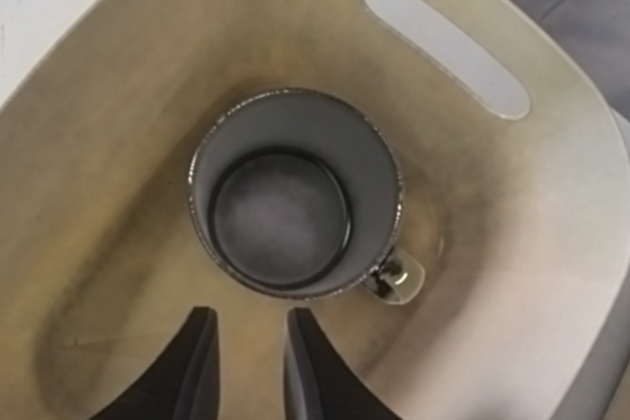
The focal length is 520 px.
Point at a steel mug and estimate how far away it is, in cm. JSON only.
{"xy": [263, 201], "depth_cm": 27.1}
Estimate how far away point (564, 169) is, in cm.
16.6
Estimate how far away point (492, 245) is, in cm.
22.1
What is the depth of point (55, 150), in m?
0.167
